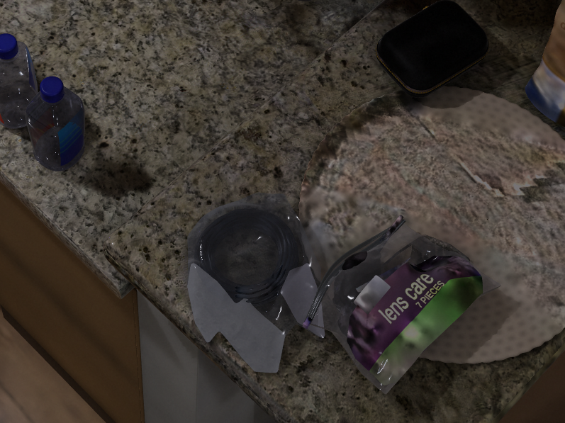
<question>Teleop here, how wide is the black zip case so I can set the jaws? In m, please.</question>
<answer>~0.14 m</answer>
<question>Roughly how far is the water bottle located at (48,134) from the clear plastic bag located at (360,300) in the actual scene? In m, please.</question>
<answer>~0.47 m</answer>
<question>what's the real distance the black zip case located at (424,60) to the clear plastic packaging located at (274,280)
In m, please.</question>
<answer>~0.36 m</answer>
